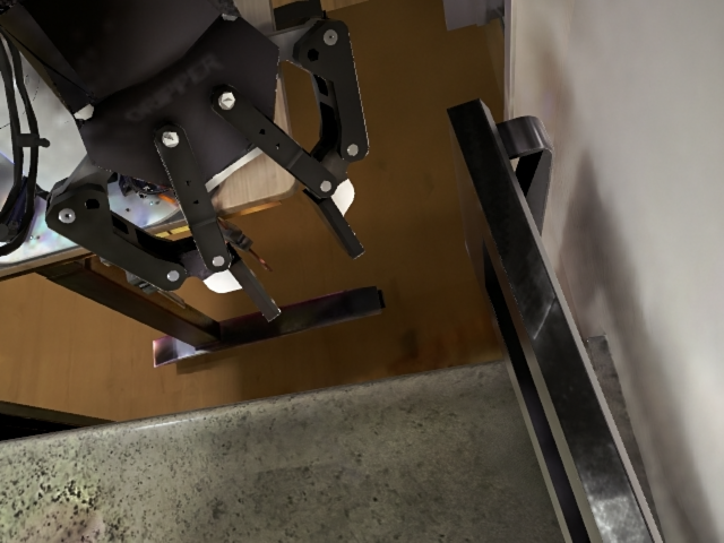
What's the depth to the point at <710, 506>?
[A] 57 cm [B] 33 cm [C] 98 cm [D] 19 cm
[B] 33 cm

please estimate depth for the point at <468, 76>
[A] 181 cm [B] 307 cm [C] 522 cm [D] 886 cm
[A] 181 cm

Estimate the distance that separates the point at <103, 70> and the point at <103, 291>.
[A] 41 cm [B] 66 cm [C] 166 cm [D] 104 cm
[D] 104 cm

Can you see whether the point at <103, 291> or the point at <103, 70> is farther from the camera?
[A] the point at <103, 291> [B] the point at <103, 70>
[A] the point at <103, 291>

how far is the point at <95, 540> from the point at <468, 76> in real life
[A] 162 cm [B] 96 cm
[A] 162 cm

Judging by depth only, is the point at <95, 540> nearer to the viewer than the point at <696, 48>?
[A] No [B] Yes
[A] No

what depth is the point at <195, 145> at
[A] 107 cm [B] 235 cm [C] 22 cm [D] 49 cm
[C] 22 cm

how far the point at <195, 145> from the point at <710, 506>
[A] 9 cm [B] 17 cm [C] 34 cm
[C] 34 cm

